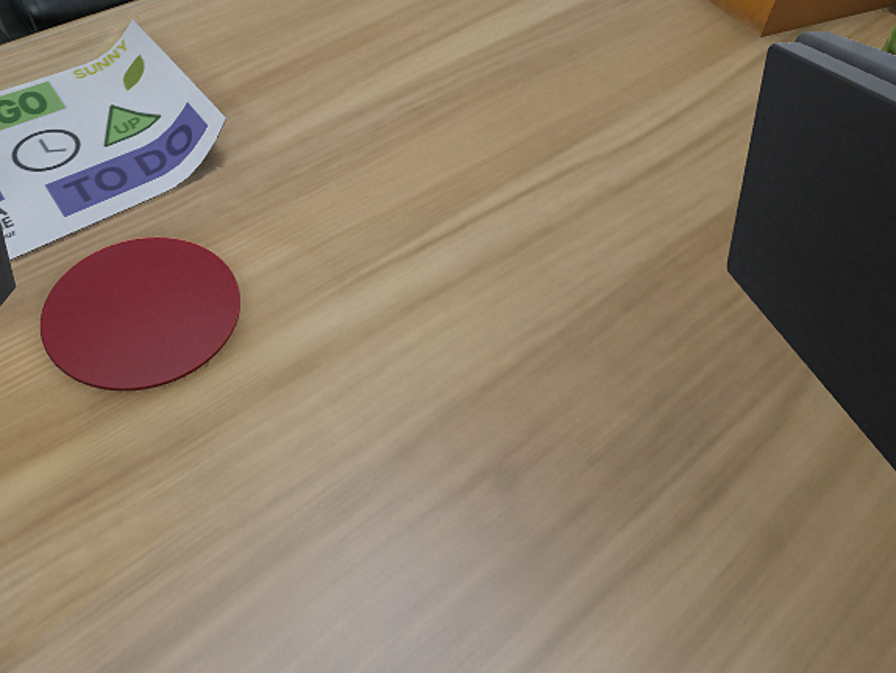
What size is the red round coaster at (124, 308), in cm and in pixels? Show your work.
Real size ≈ 8.8 cm
Opposite edges: (43, 346), (237, 281)
Size in the image = √((237 - 43)² + (346 - 281)²) = 205 px
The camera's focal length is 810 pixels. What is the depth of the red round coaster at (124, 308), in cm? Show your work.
Depth = focal length × real size / size in the image = 810 × 8.8 / 205 = 34.8 cm
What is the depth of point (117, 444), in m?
0.323
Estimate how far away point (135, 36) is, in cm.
49.3
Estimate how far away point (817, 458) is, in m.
0.329
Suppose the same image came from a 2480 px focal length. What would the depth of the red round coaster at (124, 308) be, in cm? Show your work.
Depth = focal length × real size / size in the image = 2480 × 8.8 / 205 = 106.5 cm
